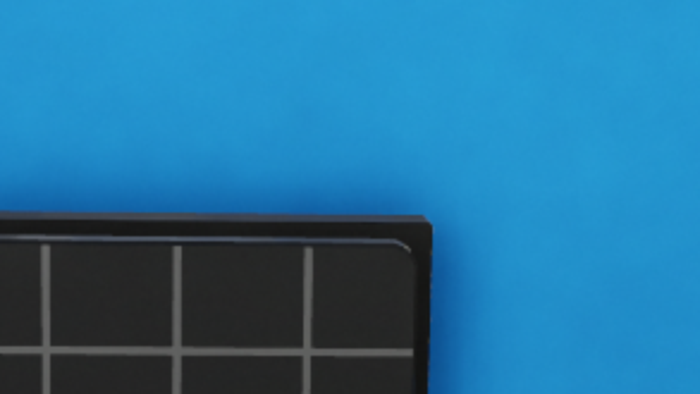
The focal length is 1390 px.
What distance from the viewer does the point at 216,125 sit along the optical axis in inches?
3.52

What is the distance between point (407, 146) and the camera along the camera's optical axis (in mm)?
90

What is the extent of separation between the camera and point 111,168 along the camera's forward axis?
0.09m

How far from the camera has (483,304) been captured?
9.2 centimetres

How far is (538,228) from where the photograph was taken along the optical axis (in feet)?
0.30

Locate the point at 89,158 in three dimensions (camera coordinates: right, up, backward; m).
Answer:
(-0.017, 0.002, -0.089)

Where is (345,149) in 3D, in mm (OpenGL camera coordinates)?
(0, 3, -90)

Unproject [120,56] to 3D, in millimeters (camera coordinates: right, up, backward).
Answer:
(-15, 9, -88)

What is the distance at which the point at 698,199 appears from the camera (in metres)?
0.09

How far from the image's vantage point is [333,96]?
0.09 meters

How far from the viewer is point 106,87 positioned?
0.290 feet

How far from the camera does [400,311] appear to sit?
8.6 centimetres
